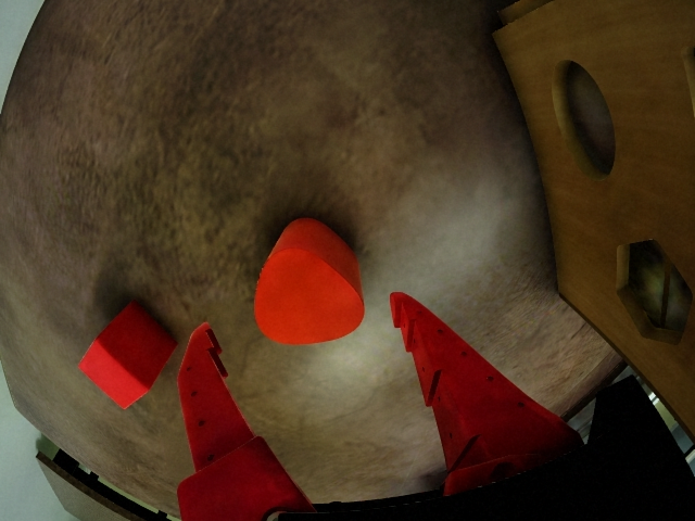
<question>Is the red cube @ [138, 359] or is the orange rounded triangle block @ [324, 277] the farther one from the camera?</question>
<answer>The red cube.</answer>
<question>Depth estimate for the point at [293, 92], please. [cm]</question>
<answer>10.1cm.</answer>
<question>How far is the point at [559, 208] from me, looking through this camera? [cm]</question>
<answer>10.8cm.</answer>
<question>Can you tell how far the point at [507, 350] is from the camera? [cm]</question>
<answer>15.4cm.</answer>
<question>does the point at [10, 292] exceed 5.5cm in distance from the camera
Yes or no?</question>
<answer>Yes.</answer>
